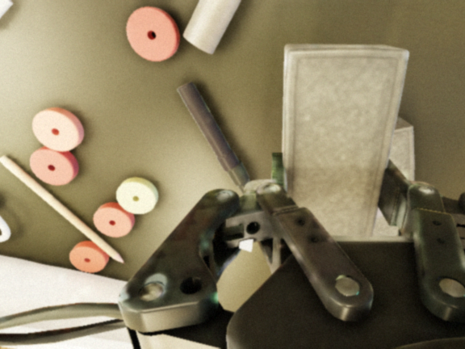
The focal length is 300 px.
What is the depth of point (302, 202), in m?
0.155
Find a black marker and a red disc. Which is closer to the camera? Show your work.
Black marker: at (226, 156), depth: about 26.8 cm
Red disc: at (118, 219), depth: about 30.1 cm
Comparison: 26.8 < 30.1
Closer to the camera: black marker
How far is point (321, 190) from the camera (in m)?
0.152
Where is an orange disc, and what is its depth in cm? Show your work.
Pixel: (56, 132)
Endpoints: (42, 144), (73, 113)
Apparent size = sqrt((73 - 42)^2 + (144 - 113)^2) = 44 px
Physical size: about 3.8 cm
Depth = focal length * physical size / apparent size = 300 * 3.8 / 44 = 25.9 cm
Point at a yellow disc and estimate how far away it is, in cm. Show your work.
Pixel: (141, 201)
Endpoints: (119, 186), (154, 204)
Apparent size = sqrt((154 - 119)^2 + (204 - 186)^2) = 39 px
Physical size: about 3.6 cm
Depth = focal length * physical size / apparent size = 300 * 3.6 / 39 = 27.7 cm
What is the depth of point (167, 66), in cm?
24.6
